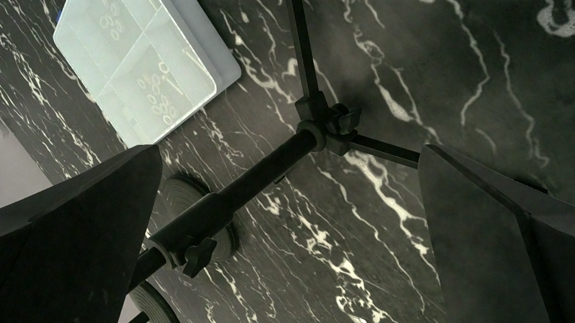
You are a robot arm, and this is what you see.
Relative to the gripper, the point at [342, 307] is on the right.
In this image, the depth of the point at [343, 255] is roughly 41.4 cm.
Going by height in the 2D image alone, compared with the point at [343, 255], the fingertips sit higher.
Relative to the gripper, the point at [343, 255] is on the right.
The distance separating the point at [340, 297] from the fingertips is 33.7 cm.
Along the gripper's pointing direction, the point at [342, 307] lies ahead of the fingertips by 4.8 cm.
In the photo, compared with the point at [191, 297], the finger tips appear higher.
